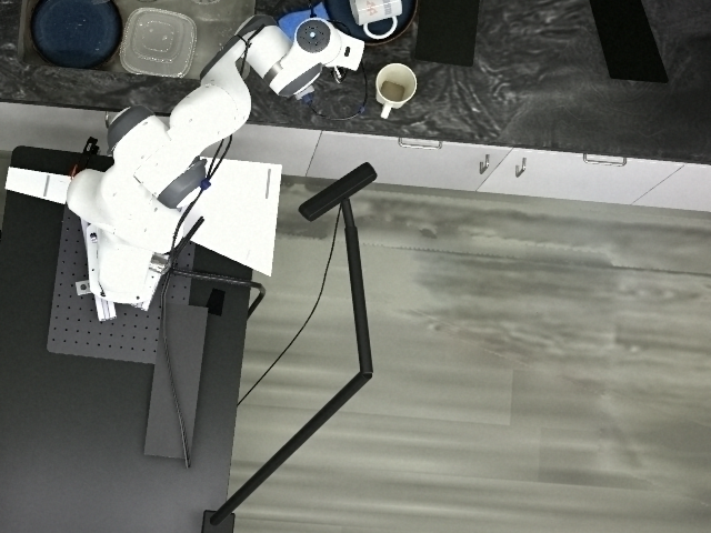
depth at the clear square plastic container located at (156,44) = 453 cm
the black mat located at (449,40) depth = 450 cm
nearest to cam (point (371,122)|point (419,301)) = point (371,122)
